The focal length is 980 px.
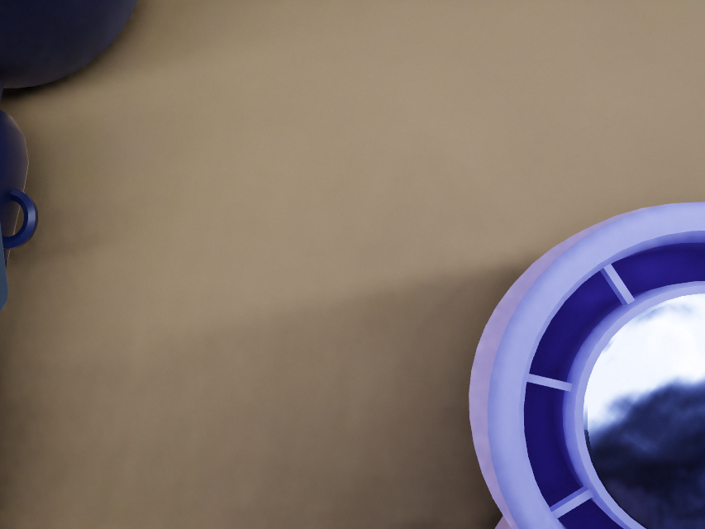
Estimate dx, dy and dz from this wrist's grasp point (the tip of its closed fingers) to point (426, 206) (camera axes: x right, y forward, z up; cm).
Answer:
(1.1, 9.9, 0.7)

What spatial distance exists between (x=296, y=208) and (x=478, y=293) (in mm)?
37

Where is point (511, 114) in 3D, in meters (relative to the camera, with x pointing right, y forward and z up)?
(0.030, 0.185, 0.028)

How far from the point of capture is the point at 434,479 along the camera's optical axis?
0.17m

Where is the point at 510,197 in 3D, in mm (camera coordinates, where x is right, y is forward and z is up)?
(29, 182, 12)

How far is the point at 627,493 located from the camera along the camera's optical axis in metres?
0.12

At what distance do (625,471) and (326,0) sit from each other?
11.0 centimetres

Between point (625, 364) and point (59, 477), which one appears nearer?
point (625, 364)

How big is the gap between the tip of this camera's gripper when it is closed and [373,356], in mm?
96

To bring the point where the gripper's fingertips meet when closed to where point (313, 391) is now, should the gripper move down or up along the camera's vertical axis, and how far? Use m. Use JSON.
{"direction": "down", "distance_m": 0.027}

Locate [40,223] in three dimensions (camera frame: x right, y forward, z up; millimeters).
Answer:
(-58, 180, 8)

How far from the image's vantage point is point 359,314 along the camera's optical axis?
17.8 centimetres

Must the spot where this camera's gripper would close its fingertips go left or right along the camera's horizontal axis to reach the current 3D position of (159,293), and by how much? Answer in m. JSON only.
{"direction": "left", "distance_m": 0.038}

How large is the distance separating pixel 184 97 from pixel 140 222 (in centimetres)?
2.5

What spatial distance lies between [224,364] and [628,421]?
80mm

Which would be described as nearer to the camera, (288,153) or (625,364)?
(625,364)

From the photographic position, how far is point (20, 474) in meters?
0.17

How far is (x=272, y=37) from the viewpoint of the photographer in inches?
7.36

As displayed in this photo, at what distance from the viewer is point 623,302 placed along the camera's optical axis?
123mm

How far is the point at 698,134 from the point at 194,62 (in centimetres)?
9.5

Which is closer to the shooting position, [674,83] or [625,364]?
[625,364]

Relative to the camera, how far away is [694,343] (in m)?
0.12

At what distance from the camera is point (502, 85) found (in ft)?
0.61

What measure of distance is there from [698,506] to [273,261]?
8.8 cm

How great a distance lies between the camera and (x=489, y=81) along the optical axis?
186 millimetres
